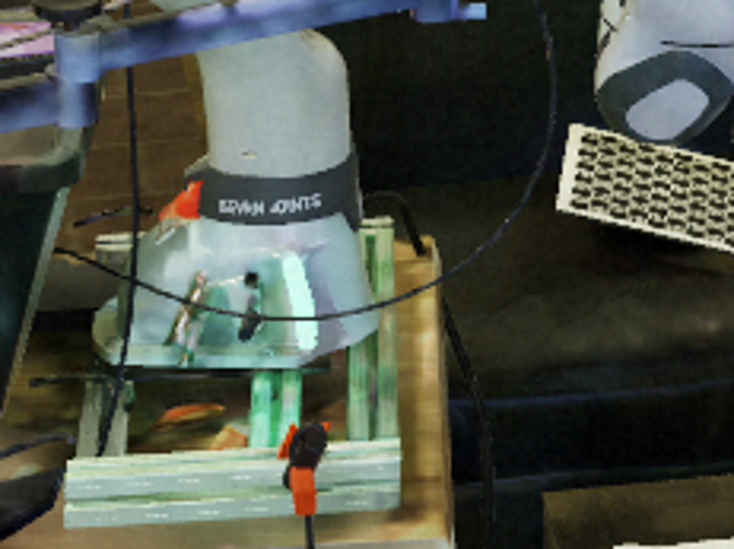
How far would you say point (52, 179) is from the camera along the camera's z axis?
3.769 meters

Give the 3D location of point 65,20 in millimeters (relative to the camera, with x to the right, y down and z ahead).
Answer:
(-190, -160, 3227)

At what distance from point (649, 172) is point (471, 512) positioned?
477 millimetres

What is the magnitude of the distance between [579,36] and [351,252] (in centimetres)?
145.3

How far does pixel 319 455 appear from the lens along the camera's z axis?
3.725 meters

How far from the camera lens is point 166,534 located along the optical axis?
377.2cm

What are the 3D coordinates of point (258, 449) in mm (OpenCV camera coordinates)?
(-80, 130, 3809)

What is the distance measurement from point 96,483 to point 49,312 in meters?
0.344

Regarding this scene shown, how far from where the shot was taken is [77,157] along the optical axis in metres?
3.783

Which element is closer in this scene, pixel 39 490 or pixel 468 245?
pixel 39 490

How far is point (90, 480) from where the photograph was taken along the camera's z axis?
377.9 centimetres

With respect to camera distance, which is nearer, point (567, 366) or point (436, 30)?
point (567, 366)

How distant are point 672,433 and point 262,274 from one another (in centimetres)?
109.8

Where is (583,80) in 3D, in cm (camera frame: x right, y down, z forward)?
(22.7, -20.3, 537.8)

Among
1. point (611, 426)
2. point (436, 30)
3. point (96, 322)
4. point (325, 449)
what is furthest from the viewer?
point (436, 30)

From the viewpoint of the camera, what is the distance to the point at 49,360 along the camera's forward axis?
13.446 ft

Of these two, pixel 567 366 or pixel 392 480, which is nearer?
pixel 392 480

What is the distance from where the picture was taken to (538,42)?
17.609ft

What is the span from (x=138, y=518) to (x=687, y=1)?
0.561 meters

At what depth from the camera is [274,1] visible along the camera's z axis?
3.290 metres

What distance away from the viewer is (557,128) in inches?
211.92

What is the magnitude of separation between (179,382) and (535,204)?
1304 millimetres

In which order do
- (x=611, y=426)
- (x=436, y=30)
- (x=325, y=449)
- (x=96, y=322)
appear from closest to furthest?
(x=325, y=449) < (x=96, y=322) < (x=611, y=426) < (x=436, y=30)
